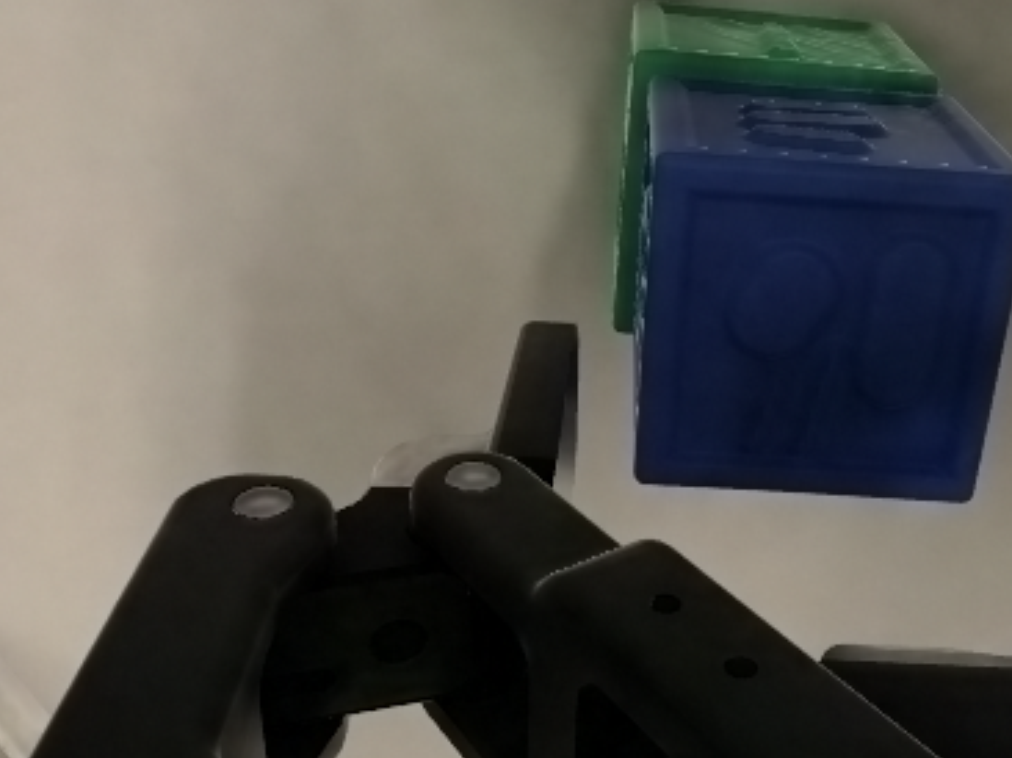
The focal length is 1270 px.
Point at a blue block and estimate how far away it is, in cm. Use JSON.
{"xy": [866, 211], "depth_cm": 17.9}
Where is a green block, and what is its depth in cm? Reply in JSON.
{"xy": [703, 31], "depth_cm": 24.8}
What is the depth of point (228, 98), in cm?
27.5
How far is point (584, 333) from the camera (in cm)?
30.1
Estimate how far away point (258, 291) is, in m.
0.295
